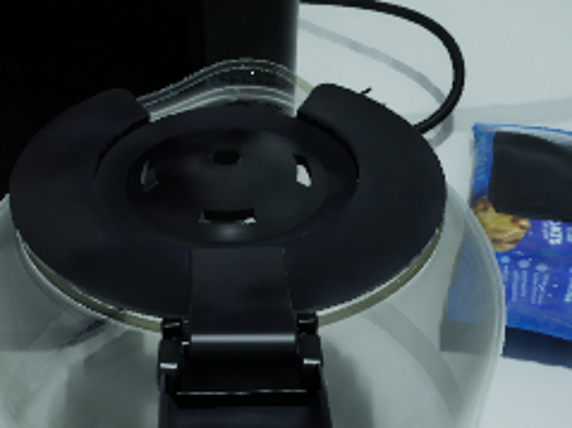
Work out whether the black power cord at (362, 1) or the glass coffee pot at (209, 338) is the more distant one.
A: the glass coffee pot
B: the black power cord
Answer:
B
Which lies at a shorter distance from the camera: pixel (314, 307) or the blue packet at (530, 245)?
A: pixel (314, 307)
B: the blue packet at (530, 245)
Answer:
A
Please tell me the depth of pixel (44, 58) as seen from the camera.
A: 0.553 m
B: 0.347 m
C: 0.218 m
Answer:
B
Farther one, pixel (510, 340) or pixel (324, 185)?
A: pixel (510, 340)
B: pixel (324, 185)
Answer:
A
